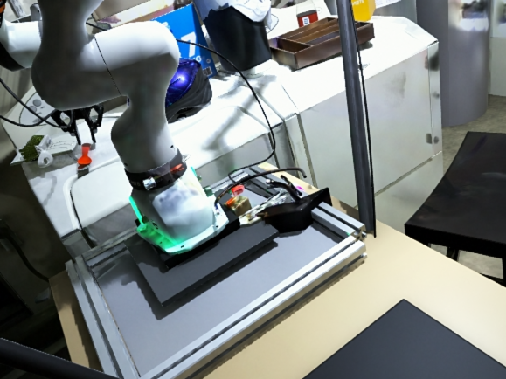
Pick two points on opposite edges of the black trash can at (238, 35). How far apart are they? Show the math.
Physical span ≈ 20.1 cm
Opposite edges: (227, 7), (252, 67)
Span in the image = √((252 − 227)² + (67 − 7)²) = 65 px
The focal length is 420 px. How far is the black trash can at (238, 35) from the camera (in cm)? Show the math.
Depth = focal length × physical span ÷ span in the image = 420 × 20.1 ÷ 65 = 129.9 cm
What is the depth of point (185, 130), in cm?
119.3
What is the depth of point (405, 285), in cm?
68.5
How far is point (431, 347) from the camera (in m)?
0.555
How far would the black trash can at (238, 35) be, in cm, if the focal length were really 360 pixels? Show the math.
Depth = focal length × physical span ÷ span in the image = 360 × 20.1 ÷ 65 = 111.3 cm
